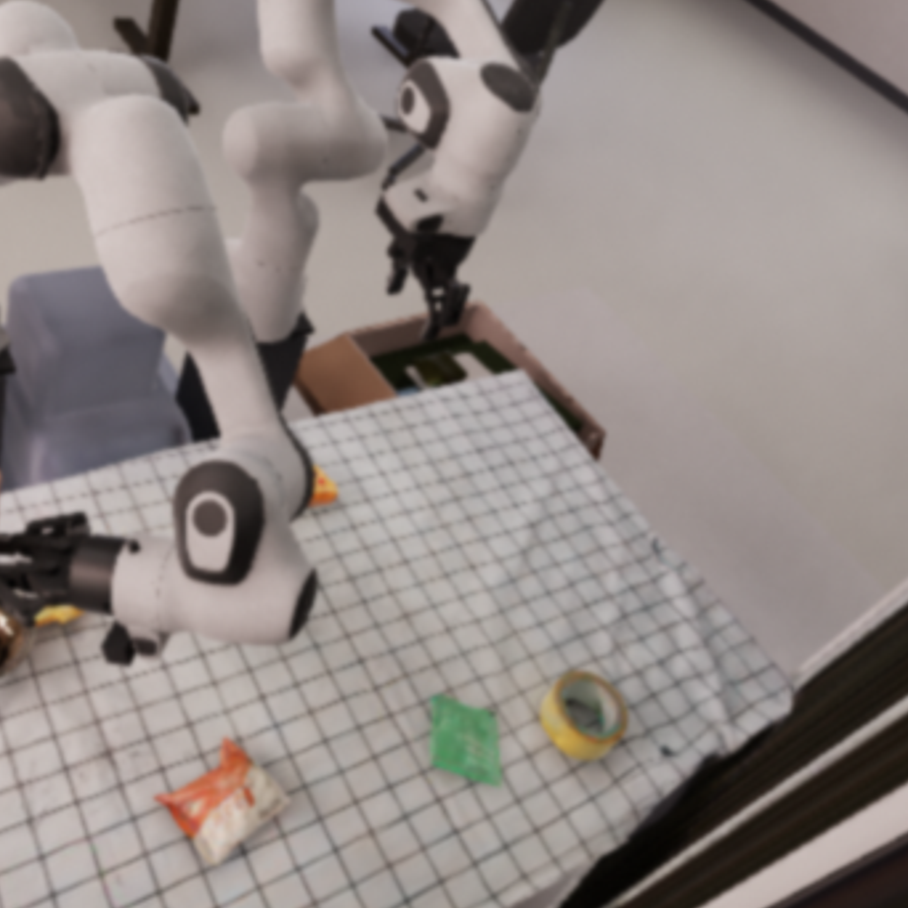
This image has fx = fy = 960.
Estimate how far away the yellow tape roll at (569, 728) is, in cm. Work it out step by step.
Actual span ≈ 11.0 cm
Edges: (557, 746), (610, 683)
Apparent span = √((610 − 557)² + (746 − 683)²) = 82 px
Distance = focal length × actual span ÷ apparent span = 960 × 11.0 ÷ 82 = 128.8 cm
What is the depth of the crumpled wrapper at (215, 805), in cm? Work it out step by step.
Actual span ≈ 10.5 cm
Edges: (185, 831), (262, 767)
Apparent span = √((262 − 185)² + (831 − 767)²) = 100 px
Distance = focal length × actual span ÷ apparent span = 960 × 10.5 ÷ 100 = 100.8 cm
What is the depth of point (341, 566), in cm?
130.9
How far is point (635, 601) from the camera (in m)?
1.426
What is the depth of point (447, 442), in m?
1.547
